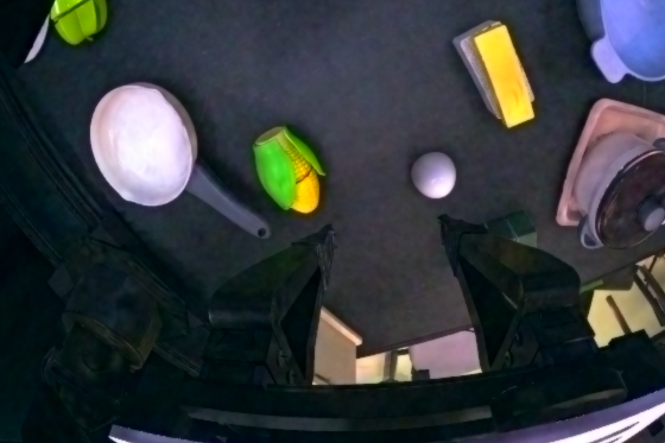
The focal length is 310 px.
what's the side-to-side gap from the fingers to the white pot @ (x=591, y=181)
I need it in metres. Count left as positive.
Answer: -0.196
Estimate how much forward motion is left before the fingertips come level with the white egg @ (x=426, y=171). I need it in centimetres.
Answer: 10.6
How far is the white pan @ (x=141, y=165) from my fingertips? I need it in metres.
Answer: 0.260
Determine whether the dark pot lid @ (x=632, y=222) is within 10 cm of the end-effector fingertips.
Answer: no
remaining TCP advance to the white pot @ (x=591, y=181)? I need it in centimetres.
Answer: 9.2
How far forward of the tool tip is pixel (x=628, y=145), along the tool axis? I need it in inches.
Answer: 3.5
